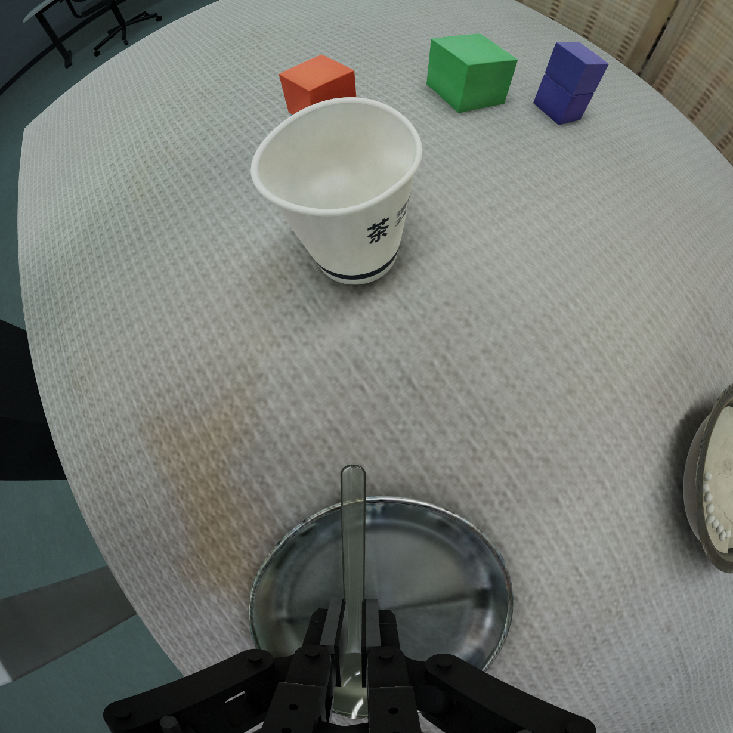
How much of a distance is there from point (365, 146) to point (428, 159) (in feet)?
0.272

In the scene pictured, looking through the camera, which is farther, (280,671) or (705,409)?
(705,409)

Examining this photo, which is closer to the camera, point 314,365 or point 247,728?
point 247,728

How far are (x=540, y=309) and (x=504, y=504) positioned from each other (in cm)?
11.8

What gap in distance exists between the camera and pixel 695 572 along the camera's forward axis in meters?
0.158

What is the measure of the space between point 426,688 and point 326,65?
0.309 m

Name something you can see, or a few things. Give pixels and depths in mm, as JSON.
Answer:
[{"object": "dark blue block", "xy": [565, 110], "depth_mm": 226}, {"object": "white cup", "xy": [354, 229], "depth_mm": 153}, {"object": "purple block", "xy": [580, 62], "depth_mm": 179}, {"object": "green block", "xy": [485, 70], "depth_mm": 207}]

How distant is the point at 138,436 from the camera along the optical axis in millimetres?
197

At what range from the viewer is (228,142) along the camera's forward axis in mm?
249

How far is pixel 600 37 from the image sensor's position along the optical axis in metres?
0.311

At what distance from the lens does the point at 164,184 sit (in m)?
0.242

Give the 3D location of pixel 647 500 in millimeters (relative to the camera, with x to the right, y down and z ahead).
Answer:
(181, 86, 175)

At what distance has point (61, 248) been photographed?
23.7cm

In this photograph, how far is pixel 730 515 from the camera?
143 millimetres

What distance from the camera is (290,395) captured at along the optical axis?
0.655 feet

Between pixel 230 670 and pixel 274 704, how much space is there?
2.5cm

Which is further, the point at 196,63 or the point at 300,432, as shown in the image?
the point at 196,63

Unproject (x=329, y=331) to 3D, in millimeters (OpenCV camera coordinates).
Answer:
(-21, -20, 207)
